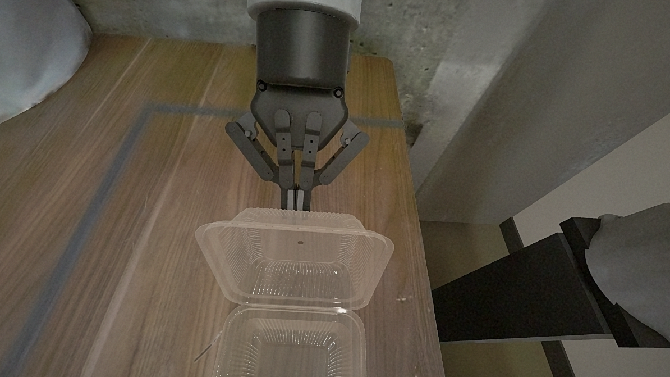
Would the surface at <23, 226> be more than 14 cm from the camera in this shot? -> Yes.
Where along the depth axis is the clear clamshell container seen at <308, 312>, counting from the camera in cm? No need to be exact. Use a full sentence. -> The distance from the camera to the clear clamshell container seen at <308, 312> is 30 cm.
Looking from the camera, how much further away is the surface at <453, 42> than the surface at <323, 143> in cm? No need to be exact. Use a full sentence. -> Relative to the surface at <323, 143>, the surface at <453, 42> is further back by 37 cm.
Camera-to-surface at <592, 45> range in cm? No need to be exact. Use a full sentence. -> The surface at <592, 45> has a depth from the camera of 61 cm.
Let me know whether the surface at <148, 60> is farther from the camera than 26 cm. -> Yes.
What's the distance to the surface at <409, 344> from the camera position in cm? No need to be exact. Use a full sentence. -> In this image, the depth of the surface at <409, 344> is roughly 32 cm.
